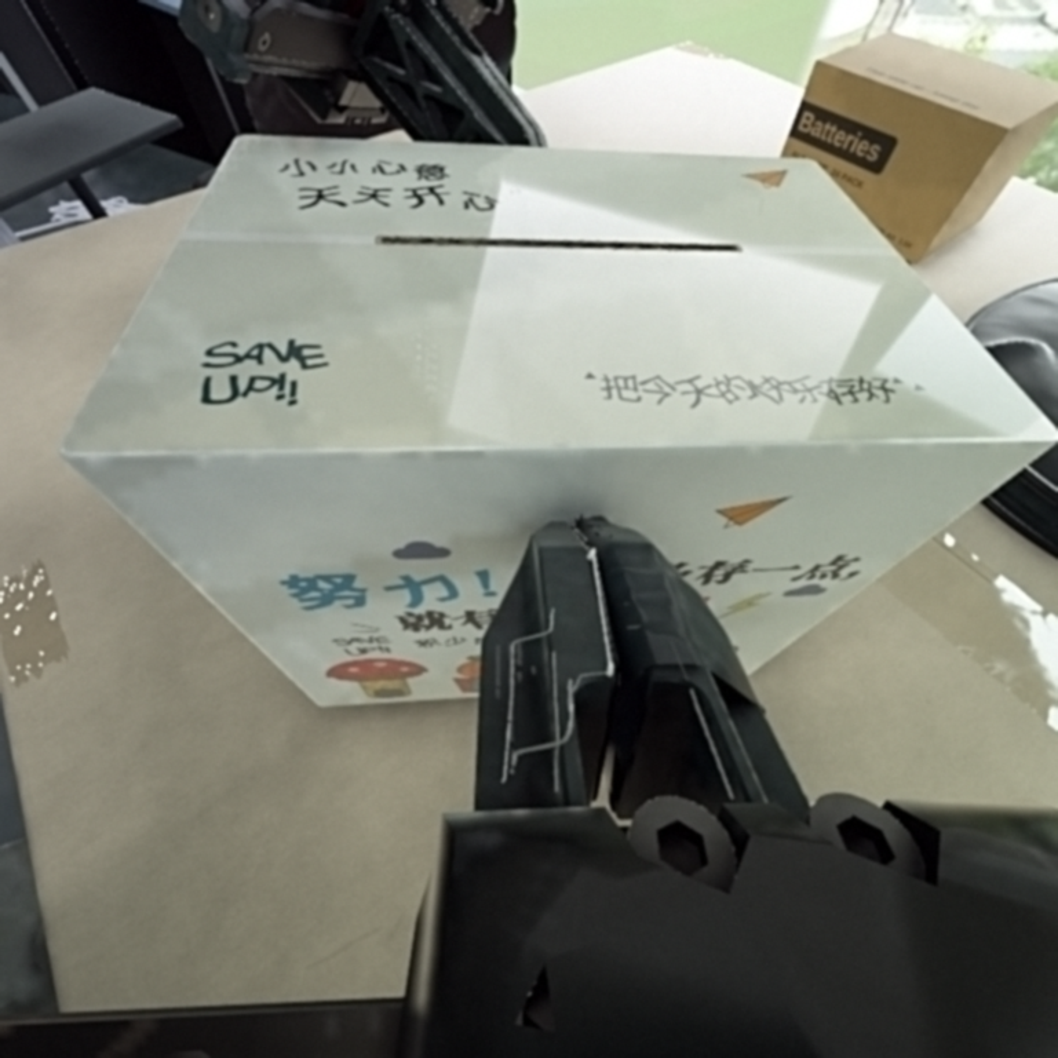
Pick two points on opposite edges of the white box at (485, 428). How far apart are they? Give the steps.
True size ≈ 16.9 cm
Endpoints: (78, 411), (1042, 452)
Apparent size = √((1042 - 78)² + (452 - 411)²) = 965 px
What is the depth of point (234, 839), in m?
0.19
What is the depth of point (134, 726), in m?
0.21
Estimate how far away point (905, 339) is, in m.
0.11
